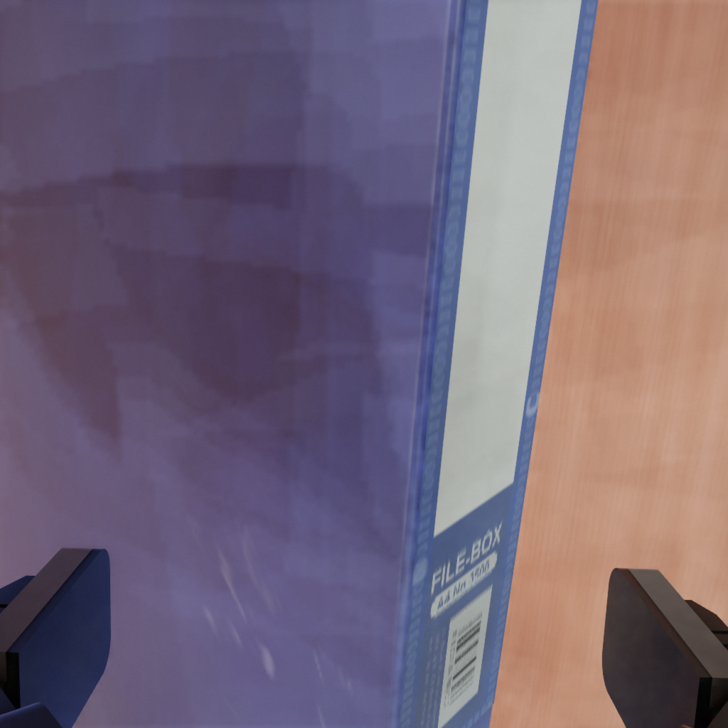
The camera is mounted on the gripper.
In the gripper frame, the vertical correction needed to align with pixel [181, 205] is 0.069 metres up.
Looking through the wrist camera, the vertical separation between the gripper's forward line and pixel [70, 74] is 0.093 metres up.
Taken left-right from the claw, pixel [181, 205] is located 0.031 metres to the left.
